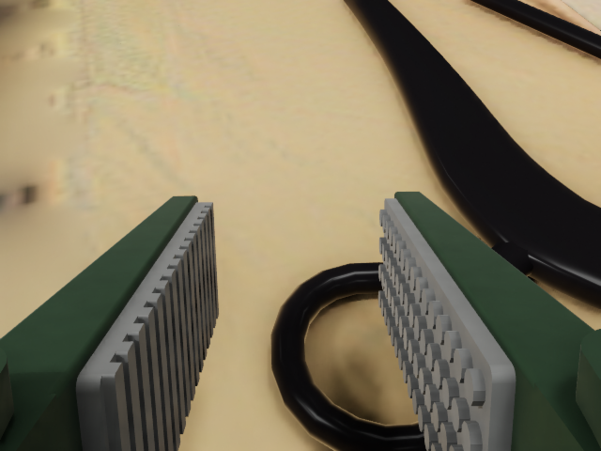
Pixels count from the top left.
### Does the direction the gripper faces take it within 23 millimetres of the point at (429, 118)?
no

### How far is the black plastic hanger @ (512, 179) from the end effector fingertips?
around 85 millimetres

### How far left/right must the TCP travel to sit in line with the point at (589, 299)?
69 millimetres to the right

### how far to the point at (582, 232) from the fingertips
around 84 millimetres

### What advance is still needed to bring the fingertips level with the point at (589, 299)?
around 30 millimetres

